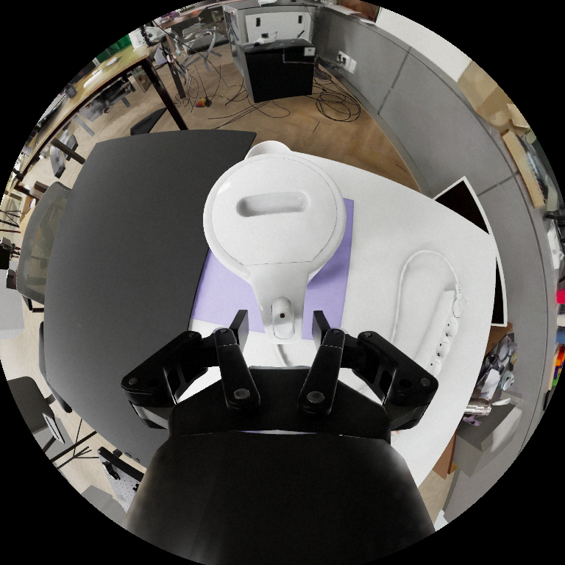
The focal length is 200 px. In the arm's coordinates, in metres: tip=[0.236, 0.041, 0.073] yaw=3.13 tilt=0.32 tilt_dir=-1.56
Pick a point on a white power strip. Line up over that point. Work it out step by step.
White power strip: at (441, 331)
Spot straight below the gripper: (281, 316)
Offset right in the picture: about 0.290 m
Offset up in the picture: about -0.051 m
Picture right, in the arm's axes = (cos(yaw), sin(yaw)) = (cos(3.13), sin(3.13)) = (-1.000, 0.012)
Picture up, in the arm's axes = (-sin(yaw), cos(yaw)) = (-0.012, -1.000)
Move = offset right * picture right + offset up * picture up = 0.290 * (-1.000, 0.012) + (-0.051) * (-0.012, -1.000) = (-0.289, 0.054) m
Target = tip + move = (0.236, 0.041) + (-0.289, 0.054) = (-0.053, 0.095) m
Distance to move = sqrt((-0.289)^2 + 0.054^2) = 0.294 m
Already lined up (within 0.02 m)? 0.294 >= 0.02, so no
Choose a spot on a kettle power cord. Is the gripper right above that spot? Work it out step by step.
Kettle power cord: at (411, 257)
Spot straight below the gripper: (281, 316)
Offset right in the picture: about 0.236 m
Offset up in the picture: about 0.087 m
Picture right, in the arm's axes = (cos(yaw), sin(yaw)) = (cos(3.13), sin(3.13)) = (-1.000, 0.012)
Picture up, in the arm's axes = (-sin(yaw), cos(yaw)) = (-0.012, -1.000)
Move = offset right * picture right + offset up * picture up = 0.236 * (-1.000, 0.012) + 0.087 * (-0.012, -1.000) = (-0.237, -0.084) m
Target = tip + move = (0.236, 0.041) + (-0.237, -0.084) = (-0.001, -0.043) m
Distance to move = sqrt((-0.237)^2 + (-0.084)^2) = 0.251 m
Lined up (within 0.02 m)? 0.251 >= 0.02, so no
